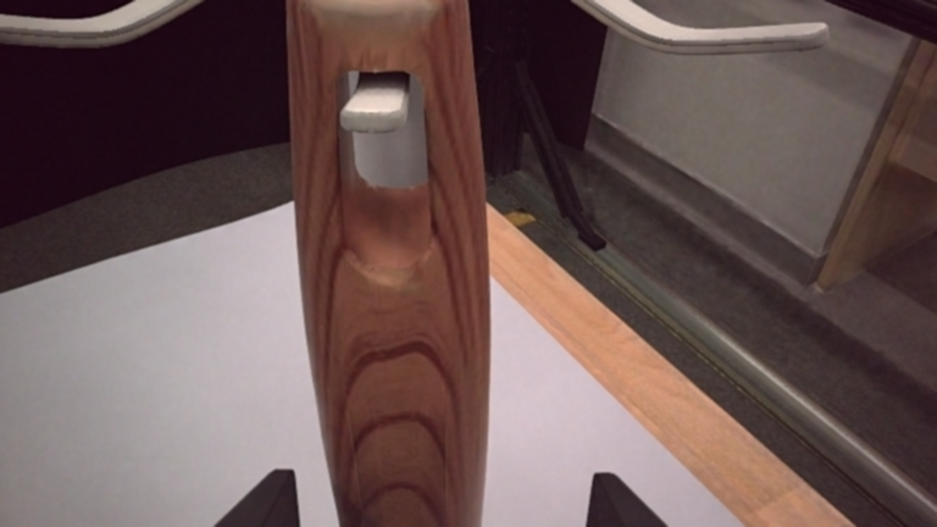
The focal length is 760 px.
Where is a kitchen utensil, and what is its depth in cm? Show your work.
Position in the image: (419, 299)
Edges: (299, 267), (489, 257)
Size in the image = sqrt((489 - 299)**2 + (267 - 257)**2) = 190 px
Actual size ~ 2.1 cm
Depth = focal length * actual size / size in the image = 760 * 2.1 / 190 = 8.4 cm
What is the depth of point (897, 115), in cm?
133.6
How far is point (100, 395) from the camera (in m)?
0.557
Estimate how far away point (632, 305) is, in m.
1.543
